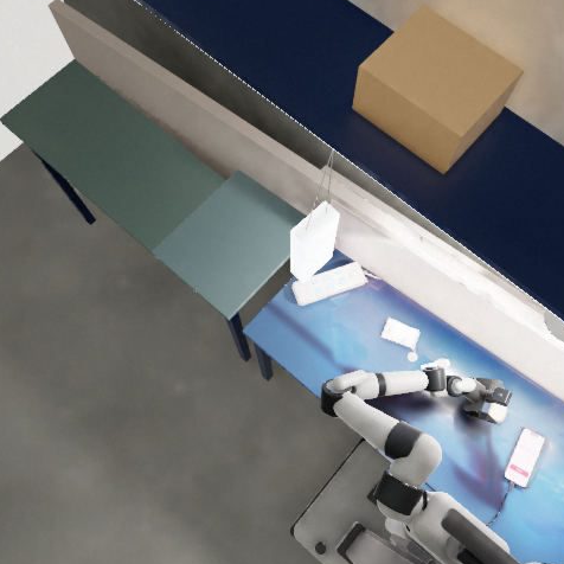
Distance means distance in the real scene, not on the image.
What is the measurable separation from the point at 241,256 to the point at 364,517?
107.9 cm

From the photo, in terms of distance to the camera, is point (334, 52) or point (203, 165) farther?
point (203, 165)

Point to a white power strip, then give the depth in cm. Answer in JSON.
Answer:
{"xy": [324, 280], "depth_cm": 165.5}

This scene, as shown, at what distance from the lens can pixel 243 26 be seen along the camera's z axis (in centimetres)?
122.7

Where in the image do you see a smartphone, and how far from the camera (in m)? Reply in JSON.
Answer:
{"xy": [518, 474], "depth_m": 1.452}

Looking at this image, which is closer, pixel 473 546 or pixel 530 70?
pixel 473 546

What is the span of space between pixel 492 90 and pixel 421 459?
74.3 centimetres

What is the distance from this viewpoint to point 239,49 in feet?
3.95

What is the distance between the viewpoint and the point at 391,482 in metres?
1.11

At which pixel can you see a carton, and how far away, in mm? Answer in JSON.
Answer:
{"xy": [422, 102], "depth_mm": 999}

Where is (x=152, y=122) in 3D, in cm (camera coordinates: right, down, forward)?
(-45.0, -55.0, 191.7)

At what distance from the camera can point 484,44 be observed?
1047 mm

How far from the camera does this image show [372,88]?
1050 mm

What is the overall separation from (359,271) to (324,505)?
3.029ft

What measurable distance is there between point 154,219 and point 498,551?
136.6 cm

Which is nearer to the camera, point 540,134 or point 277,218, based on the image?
point 540,134

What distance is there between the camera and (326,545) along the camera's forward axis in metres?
1.89

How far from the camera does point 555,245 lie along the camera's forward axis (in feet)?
3.35

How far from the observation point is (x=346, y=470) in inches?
78.49

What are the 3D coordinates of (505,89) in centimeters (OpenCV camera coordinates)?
(41.7, -35.5, 100.7)
